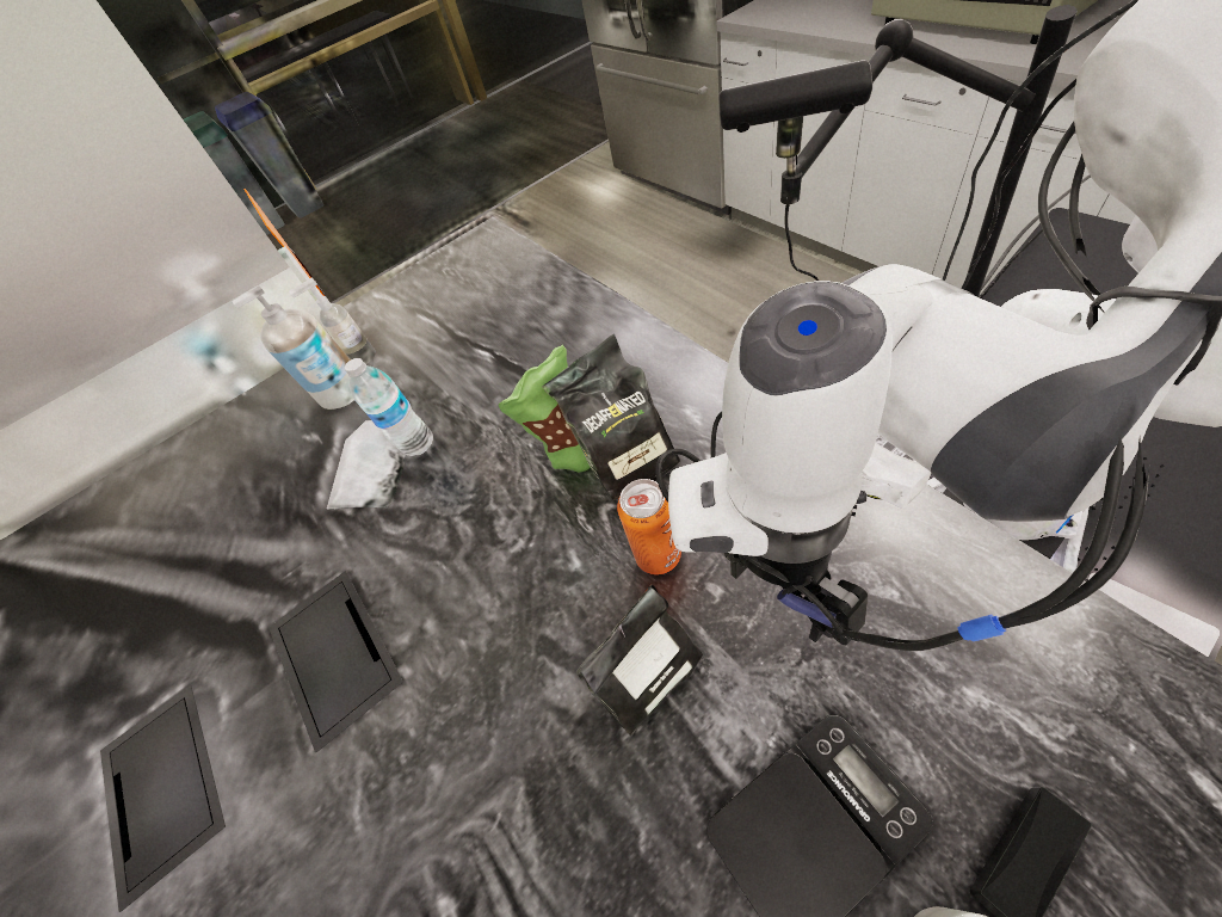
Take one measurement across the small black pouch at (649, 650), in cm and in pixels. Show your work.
Actual size ≈ 13.3 cm
Edges: (600, 701), (677, 622)
Apparent size = √((677 - 600)² + (701 - 622)²) = 110 px
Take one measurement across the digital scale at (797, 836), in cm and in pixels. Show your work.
Actual size ≈ 19.3 cm
Edges: (746, 895), (890, 768)
Apparent size = √((890 - 746)² + (895 - 768)²) = 192 px
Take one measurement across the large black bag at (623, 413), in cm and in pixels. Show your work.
Actual size ≈ 13.1 cm
Edges: (577, 441), (651, 397)
Apparent size = √((651 - 577)² + (441 - 397)²) = 86 px
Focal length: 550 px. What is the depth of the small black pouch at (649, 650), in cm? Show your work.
Distance = focal length × actual size / apparent size = 550 × 13.3 / 110 = 66.5 cm
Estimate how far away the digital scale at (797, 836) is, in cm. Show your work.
Distance = focal length × actual size / apparent size = 550 × 19.3 / 192 = 55.3 cm
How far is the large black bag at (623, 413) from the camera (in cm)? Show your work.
Distance = focal length × actual size / apparent size = 550 × 13.1 / 86 = 83.8 cm
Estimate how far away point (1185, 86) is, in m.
0.29
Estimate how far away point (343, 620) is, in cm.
81.7
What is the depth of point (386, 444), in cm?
100.0
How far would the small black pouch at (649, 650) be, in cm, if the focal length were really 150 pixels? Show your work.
Distance = focal length × actual size / apparent size = 150 × 13.3 / 110 = 18.1 cm
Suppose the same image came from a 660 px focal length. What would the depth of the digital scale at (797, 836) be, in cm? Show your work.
Distance = focal length × actual size / apparent size = 660 × 19.3 / 192 = 66.3 cm
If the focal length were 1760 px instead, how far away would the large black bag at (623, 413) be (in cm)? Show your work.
Distance = focal length × actual size / apparent size = 1760 × 13.1 / 86 = 268.1 cm
